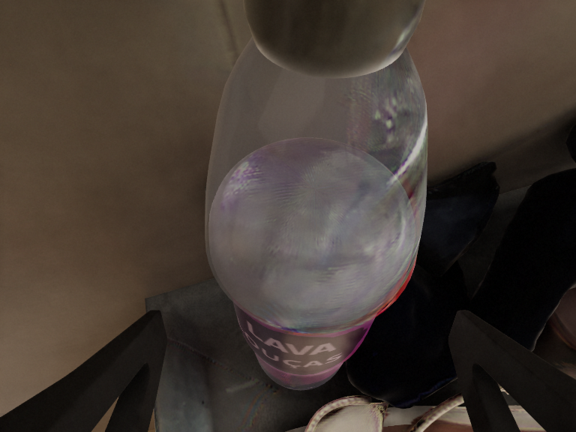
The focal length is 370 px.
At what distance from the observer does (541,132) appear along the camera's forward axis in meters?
0.188

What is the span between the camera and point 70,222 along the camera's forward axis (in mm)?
152

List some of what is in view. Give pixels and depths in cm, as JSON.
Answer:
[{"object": "plastic bottle", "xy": [296, 274], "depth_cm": 7.9}]

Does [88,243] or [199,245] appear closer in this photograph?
[88,243]

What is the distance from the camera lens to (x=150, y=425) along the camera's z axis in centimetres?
101.0

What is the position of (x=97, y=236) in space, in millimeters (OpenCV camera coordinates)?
(-86, 9, 166)

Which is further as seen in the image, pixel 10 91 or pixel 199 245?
pixel 199 245

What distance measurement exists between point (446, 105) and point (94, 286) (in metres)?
0.202

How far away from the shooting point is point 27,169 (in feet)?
0.399

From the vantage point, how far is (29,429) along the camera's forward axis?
0.062 metres

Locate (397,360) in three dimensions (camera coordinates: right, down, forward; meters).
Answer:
(0.055, 0.073, 0.184)

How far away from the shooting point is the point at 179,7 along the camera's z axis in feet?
0.296

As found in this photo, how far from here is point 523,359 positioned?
8.3cm

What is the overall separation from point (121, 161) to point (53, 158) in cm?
2.0

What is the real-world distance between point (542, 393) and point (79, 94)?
0.134 meters

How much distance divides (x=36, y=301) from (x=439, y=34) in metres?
0.234

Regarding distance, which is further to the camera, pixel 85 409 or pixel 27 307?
pixel 27 307

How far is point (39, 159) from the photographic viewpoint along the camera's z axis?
0.119 metres
